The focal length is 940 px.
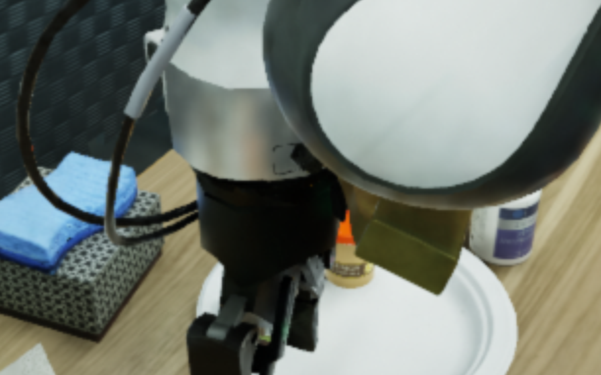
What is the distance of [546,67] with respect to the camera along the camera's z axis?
0.831 ft

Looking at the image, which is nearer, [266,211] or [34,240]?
[266,211]

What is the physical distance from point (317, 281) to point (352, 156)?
9.59 inches

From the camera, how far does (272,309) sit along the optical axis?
471 millimetres

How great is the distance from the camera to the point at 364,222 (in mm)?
380

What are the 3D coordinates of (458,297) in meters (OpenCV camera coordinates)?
(0.113, 0.078, 0.712)

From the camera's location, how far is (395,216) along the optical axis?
378 mm

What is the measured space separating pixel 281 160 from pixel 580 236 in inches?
17.48

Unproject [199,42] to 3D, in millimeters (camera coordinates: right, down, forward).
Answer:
(-41, -58, 375)

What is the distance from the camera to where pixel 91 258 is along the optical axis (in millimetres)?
659

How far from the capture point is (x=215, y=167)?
1.330 feet

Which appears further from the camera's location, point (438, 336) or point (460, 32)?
point (438, 336)

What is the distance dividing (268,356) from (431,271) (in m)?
0.125

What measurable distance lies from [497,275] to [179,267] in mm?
241

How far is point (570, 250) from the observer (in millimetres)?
765

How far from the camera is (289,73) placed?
27.7 cm

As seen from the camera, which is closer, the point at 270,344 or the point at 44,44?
the point at 44,44
